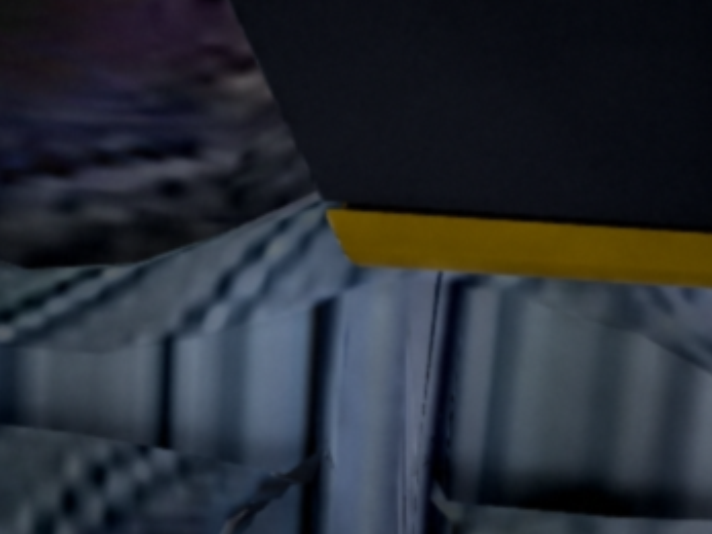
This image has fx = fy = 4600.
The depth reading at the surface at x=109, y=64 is 348 mm.
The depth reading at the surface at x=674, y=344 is 307 mm.
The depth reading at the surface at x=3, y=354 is 311 mm.
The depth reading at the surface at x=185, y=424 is 311 mm.
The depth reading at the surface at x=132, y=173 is 345 mm.
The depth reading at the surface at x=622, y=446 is 308 mm.
